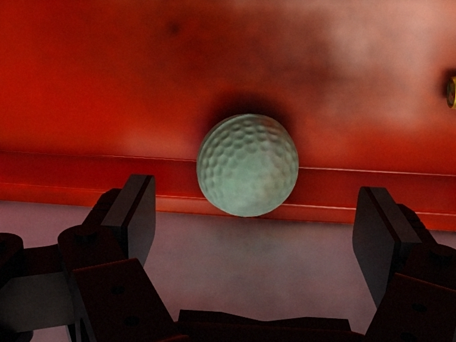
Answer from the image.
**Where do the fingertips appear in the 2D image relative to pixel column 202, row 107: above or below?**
below

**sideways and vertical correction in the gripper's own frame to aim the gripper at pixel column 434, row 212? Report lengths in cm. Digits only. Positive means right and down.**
(+7.6, +2.5)

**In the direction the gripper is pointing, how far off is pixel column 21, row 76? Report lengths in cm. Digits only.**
6.3

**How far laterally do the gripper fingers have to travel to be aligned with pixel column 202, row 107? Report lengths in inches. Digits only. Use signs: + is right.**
-0.8

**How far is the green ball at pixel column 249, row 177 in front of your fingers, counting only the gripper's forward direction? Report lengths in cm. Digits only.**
2.5

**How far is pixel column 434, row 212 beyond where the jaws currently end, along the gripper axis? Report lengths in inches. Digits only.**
2.0

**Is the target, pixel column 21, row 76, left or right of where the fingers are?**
left

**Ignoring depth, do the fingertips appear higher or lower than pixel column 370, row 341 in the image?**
higher

